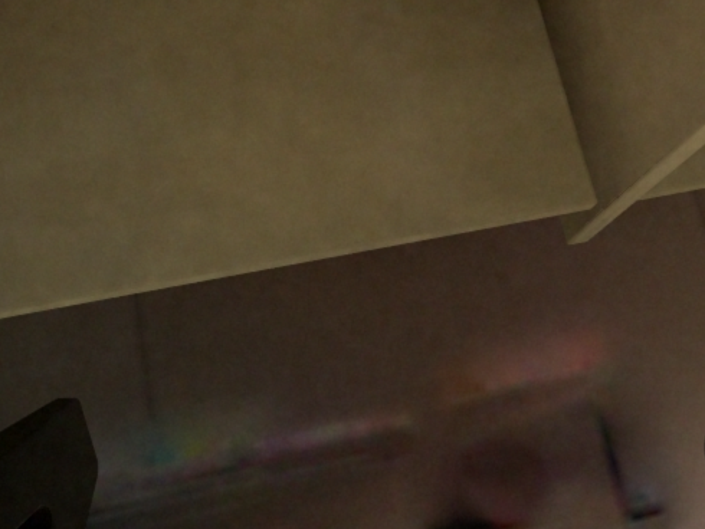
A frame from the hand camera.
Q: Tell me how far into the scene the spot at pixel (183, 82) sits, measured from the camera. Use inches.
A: ~24.1in
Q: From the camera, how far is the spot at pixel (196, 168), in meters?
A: ~0.596m
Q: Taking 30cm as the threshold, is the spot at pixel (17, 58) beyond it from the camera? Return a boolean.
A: True
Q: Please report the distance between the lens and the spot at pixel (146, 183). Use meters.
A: ~0.591m
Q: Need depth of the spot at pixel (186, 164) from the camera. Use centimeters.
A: ~59.6cm
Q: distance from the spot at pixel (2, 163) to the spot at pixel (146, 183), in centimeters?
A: ~10.1cm
